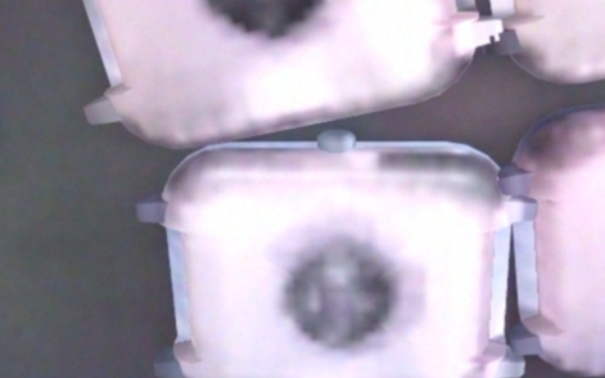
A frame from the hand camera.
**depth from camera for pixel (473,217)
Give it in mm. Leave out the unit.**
93

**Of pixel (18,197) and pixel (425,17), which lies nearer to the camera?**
pixel (425,17)

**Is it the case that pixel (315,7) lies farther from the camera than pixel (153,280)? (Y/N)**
N.

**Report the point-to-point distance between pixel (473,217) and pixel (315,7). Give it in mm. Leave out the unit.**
31

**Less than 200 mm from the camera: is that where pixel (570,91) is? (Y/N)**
Y.

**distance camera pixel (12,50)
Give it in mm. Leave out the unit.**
102

